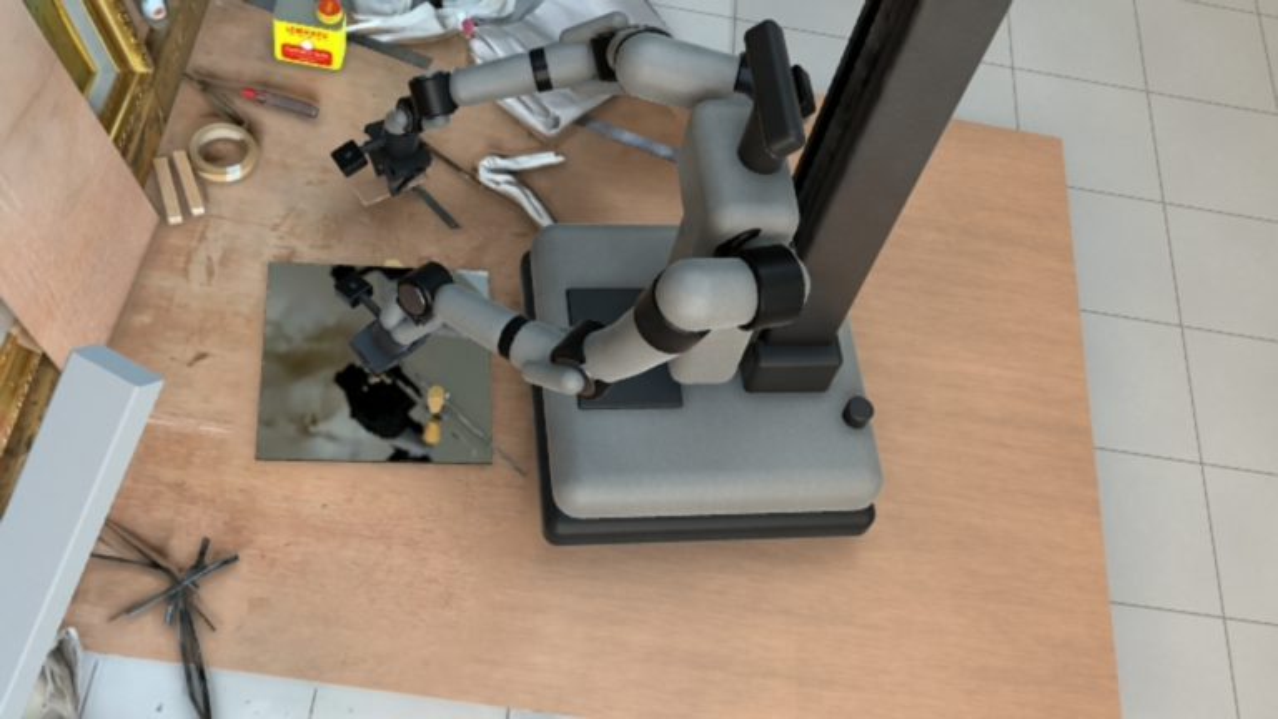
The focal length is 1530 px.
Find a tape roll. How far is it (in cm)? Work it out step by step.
Location: (202, 137)
Endpoints: (189, 152), (255, 152)
Size in pixels = 255 − 189 = 66 px
Actual size ≈ 10.3 cm
Depth = focal length × actual size / size in pixels = 1530 × 10.3 / 66 = 238.8 cm
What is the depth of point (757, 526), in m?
2.19
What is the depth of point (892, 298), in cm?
257.0
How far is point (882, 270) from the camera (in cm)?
259.8
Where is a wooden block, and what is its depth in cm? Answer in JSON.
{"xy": [182, 157], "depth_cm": 244.9}
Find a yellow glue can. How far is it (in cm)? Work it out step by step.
Location: (307, 30)
Endpoints: (274, 35), (345, 35)
Size in pixels = 345 − 274 = 71 px
Actual size ≈ 11.7 cm
Depth = focal length × actual size / size in pixels = 1530 × 11.7 / 71 = 252.1 cm
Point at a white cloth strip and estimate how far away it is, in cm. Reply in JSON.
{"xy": [518, 188], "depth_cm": 252.5}
